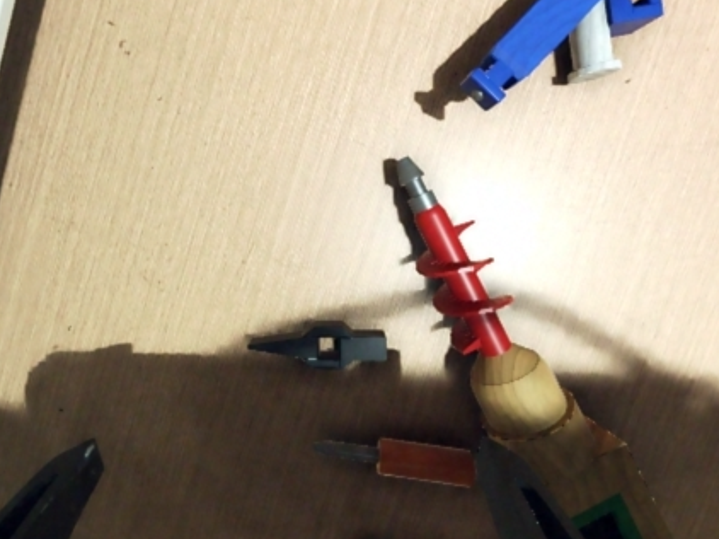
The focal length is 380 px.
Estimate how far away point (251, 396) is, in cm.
14.7
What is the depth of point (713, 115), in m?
0.135
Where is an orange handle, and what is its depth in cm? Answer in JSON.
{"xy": [397, 452], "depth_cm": 13.6}
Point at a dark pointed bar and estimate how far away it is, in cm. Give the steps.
Location: (351, 343)
Edge pixels: (247, 345), (386, 345)
Size in pixels = 386 - 247 = 139 px
Physical size ≈ 5.1 cm
Distance from the camera = focal length * physical size / size in pixels = 380 * 5.1 / 139 = 13.9 cm
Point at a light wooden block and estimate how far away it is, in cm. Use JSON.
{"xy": [592, 490], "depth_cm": 11.2}
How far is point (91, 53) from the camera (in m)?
0.144
